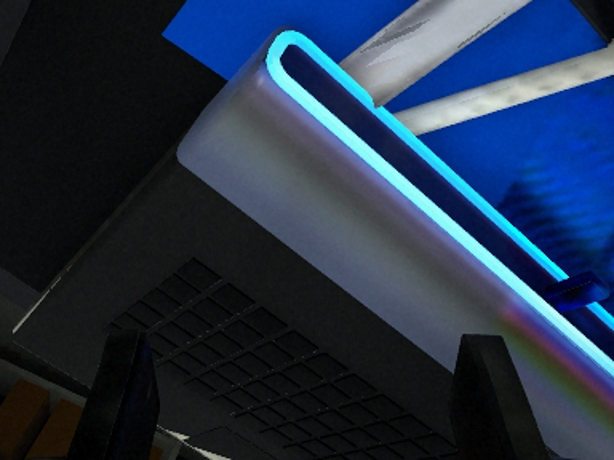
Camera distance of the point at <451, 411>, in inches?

Approx. 4.8 inches

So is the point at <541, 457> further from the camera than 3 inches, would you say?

Yes

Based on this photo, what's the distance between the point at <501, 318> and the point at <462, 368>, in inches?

Approx. 4.9 inches

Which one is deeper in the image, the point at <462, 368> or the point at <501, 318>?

The point at <501, 318>

